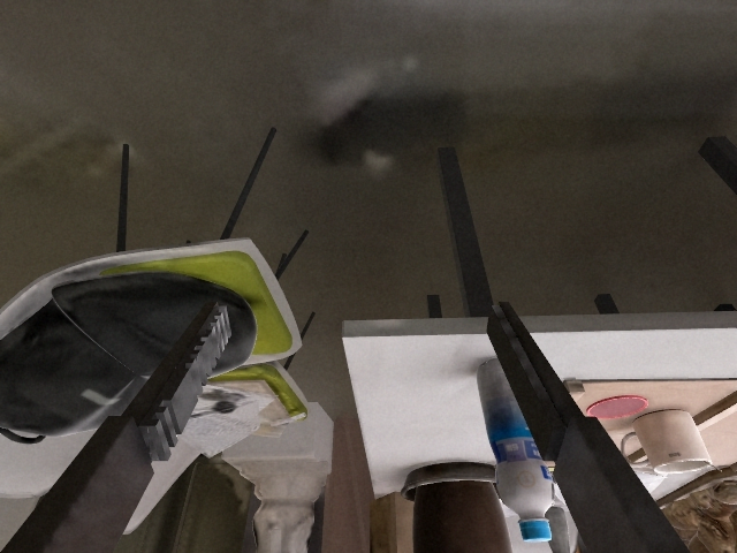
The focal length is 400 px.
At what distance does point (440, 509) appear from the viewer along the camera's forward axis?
0.90 m

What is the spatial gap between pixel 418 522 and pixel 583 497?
0.99 m

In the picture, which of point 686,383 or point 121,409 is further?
point 121,409

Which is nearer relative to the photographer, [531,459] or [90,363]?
[531,459]

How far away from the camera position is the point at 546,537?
1.402 ft

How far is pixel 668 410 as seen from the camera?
2.214 feet

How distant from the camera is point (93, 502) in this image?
0.08 m

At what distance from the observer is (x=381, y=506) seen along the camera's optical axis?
1.20 meters

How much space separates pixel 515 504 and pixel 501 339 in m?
0.41

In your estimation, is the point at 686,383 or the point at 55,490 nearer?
the point at 55,490

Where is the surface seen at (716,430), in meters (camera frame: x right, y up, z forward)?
(0.655, -0.289, 0.761)

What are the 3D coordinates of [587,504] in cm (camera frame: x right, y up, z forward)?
(4.5, -4.7, 8.4)

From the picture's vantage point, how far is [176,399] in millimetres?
103

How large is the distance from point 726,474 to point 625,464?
1.27m

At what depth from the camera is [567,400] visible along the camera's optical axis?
10.0cm

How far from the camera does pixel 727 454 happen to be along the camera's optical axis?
34.57 inches

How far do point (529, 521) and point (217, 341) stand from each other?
452 mm
